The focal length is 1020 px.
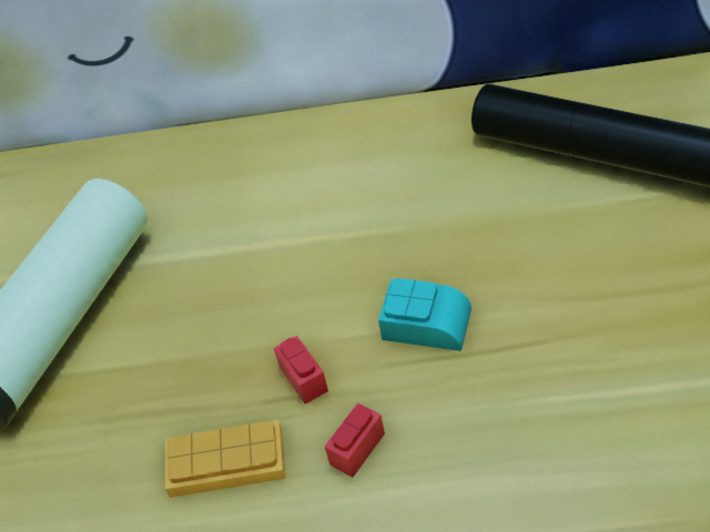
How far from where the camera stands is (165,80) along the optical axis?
0.722 m

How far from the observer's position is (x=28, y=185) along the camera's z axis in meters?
0.728

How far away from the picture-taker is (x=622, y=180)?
2.159 feet

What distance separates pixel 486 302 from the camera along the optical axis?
60.8 centimetres

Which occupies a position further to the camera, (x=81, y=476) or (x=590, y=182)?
(x=590, y=182)

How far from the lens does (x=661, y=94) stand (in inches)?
27.80

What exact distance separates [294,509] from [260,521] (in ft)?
0.062

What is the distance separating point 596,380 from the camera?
0.562 m

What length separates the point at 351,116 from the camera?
732mm

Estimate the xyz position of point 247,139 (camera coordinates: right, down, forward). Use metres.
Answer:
(-0.076, -0.091, 0.731)

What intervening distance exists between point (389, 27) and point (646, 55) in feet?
0.611

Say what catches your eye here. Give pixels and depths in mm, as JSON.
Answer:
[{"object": "red brick", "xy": [343, 454], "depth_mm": 530}, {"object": "black microphone", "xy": [505, 110], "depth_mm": 668}, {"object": "teal curved brick", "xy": [437, 319], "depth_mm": 580}, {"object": "orange brick", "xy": [219, 467], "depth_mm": 541}]

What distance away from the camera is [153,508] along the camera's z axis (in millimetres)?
546

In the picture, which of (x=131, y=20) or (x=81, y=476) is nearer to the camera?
(x=81, y=476)

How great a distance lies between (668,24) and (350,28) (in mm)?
223

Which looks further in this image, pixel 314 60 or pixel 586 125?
pixel 314 60

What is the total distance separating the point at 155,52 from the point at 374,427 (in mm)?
320

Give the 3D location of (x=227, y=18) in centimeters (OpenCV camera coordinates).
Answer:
(-8.5, -16.7, 68.9)
